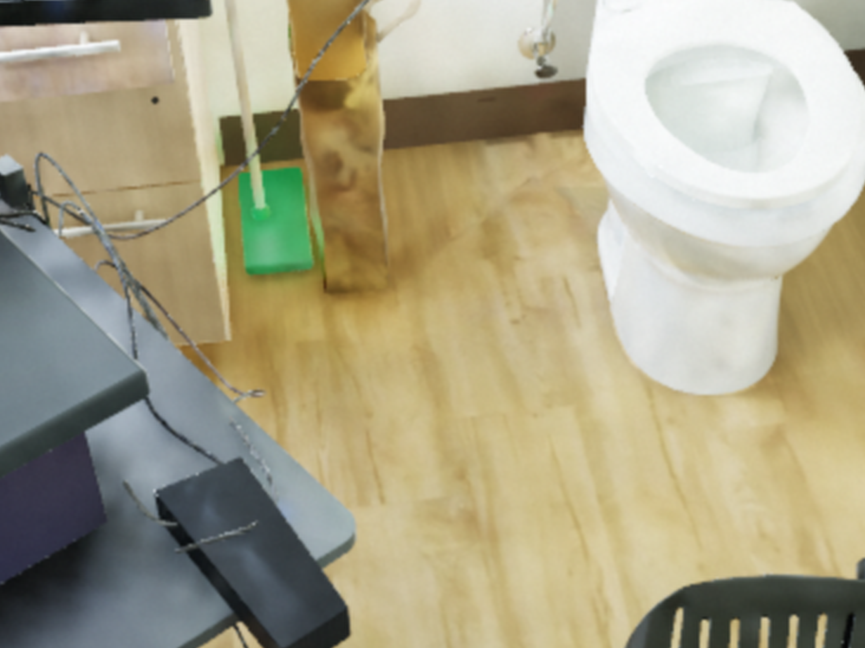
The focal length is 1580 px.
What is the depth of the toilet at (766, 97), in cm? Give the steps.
Physical size ≈ 33.9 cm
Edges: (600, 112), (857, 89)
Size in pixels = √((857 − 600)² + (112 − 89)²) = 258 px
Depth = focal length × physical size / size in pixels = 1580 × 33.9 / 258 = 207.6 cm
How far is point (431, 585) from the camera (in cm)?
212.3
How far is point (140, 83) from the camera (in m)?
1.739
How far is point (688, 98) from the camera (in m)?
2.204
